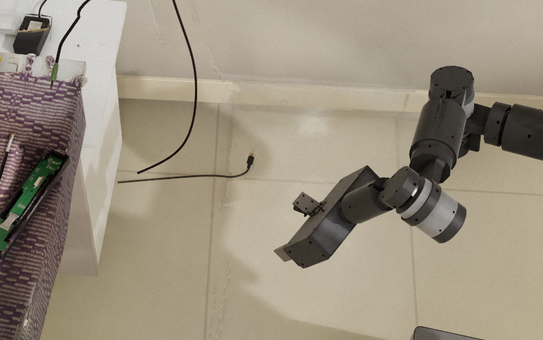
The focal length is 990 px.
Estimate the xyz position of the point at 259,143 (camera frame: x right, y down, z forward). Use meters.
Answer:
(-0.028, -0.062, 2.334)

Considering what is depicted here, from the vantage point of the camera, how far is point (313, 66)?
2281mm

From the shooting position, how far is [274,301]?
2.121 metres

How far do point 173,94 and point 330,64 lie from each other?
1.251 feet

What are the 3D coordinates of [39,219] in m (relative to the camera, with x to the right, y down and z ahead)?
(-0.321, 0.069, 1.372)

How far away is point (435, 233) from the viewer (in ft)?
4.297

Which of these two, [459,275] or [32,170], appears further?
[459,275]

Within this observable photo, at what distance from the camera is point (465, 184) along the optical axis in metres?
2.315

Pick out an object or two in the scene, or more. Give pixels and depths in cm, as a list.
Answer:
- translucent white container [13, 24]: 182.2 cm
- black housing [32, 197]: 137.4 cm
- black power adapter [30, 42]: 180.1 cm

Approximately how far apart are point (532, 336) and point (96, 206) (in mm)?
962

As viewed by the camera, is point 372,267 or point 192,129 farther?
point 192,129

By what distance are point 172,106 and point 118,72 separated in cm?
15.5

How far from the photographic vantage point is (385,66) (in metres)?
2.282

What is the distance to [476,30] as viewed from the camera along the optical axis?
217.4 centimetres

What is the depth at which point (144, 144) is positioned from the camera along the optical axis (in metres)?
2.309

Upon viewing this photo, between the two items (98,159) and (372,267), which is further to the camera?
(372,267)

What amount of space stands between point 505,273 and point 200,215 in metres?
0.688

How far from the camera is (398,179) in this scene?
1310 millimetres
